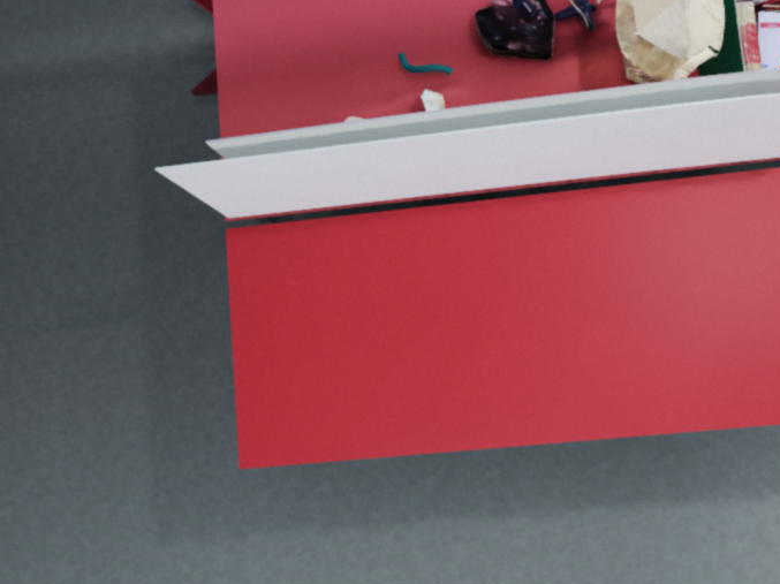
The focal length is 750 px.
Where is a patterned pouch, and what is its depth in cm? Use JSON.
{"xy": [524, 16], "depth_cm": 189.9}
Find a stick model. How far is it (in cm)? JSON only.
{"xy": [661, 30], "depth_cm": 162.9}
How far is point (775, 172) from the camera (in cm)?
183.5
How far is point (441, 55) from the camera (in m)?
1.94
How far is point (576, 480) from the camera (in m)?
2.50
